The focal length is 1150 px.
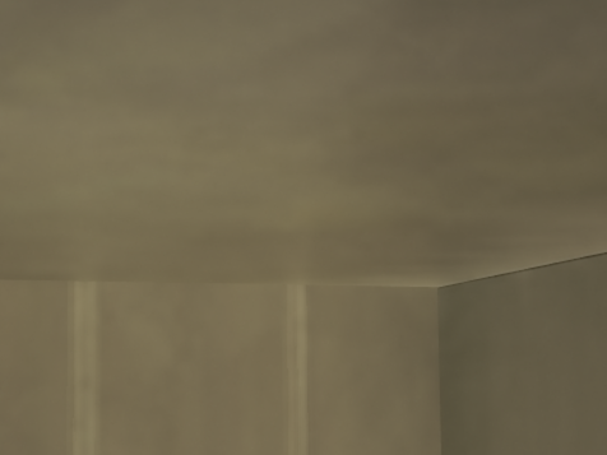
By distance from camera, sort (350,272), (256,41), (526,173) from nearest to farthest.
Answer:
(256,41), (526,173), (350,272)

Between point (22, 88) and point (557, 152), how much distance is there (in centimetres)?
7.2

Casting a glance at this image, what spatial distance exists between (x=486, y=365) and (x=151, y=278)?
0.321 feet

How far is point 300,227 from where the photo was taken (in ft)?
0.73

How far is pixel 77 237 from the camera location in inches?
9.17

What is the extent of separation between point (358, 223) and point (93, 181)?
0.06 metres

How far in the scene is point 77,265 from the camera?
287mm

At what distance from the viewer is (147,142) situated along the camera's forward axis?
5.61 inches

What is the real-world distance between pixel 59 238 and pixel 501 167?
0.11 meters

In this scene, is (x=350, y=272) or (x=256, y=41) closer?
(x=256, y=41)

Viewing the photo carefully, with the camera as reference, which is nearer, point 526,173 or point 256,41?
point 256,41

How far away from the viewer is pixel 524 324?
30.5 cm

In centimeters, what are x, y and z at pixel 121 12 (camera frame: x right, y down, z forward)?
(-1.5, -1.8, 9.3)

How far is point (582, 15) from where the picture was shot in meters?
0.10

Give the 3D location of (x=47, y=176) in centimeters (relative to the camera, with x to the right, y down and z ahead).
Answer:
(-3.7, -0.7, 16.5)

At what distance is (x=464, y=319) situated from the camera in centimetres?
34.0

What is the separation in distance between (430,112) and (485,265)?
0.564 ft

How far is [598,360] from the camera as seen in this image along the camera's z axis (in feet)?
0.88

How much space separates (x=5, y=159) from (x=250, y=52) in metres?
0.06

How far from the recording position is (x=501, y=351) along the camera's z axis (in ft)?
1.04

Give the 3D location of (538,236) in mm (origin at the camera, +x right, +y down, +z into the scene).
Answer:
(48, 2, 239)

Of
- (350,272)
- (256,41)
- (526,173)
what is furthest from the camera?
(350,272)
